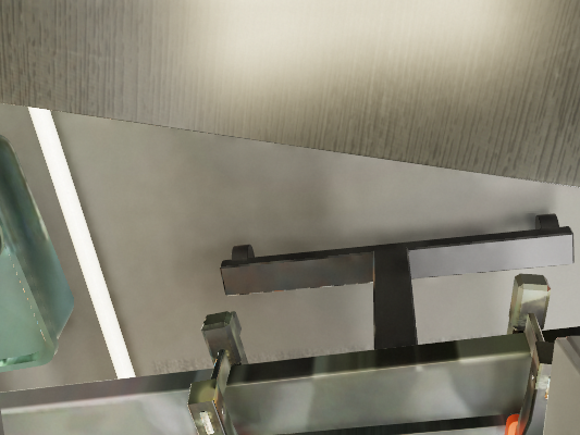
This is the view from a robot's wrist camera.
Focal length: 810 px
The point at (81, 355) lies at roughly 1.64 m from the camera.
In camera coordinates, the point at (527, 86) has a depth of 0.38 m.
Between the point at (420, 258) and the point at (576, 425), the one that comes first in depth is the point at (576, 425).
